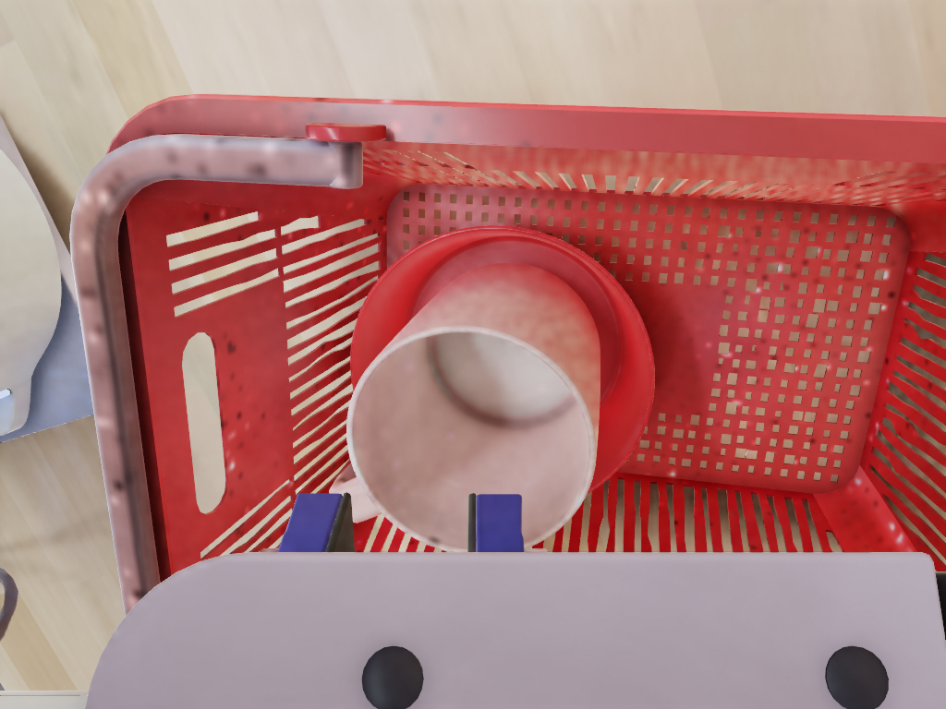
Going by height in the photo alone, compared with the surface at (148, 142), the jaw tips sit lower.
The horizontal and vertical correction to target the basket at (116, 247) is 8 cm left and 6 cm up.
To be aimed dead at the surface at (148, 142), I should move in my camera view up.
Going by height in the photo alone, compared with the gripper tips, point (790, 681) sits lower.
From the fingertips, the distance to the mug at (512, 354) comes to 16 cm.
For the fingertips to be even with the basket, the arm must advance 4 cm.
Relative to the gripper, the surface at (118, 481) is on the left.
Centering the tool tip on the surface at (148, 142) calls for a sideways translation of 6 cm left.
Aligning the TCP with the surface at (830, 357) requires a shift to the right.
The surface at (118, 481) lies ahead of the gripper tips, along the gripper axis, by 3 cm.
